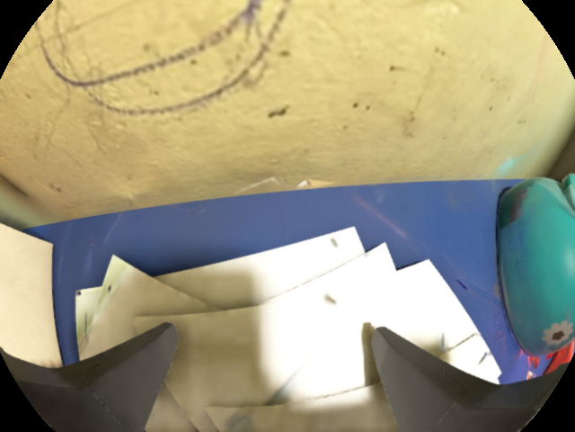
As the crow flies, the white card at <361, 266> to the spot at <65, 289> is 216 millimetres.
As for the spot at <246, 44> and the white card at <361, 266>, the farther away is the white card at <361, 266>.
distance from the spot at <387, 113> to the spot at <102, 319> is roughly 204 millimetres
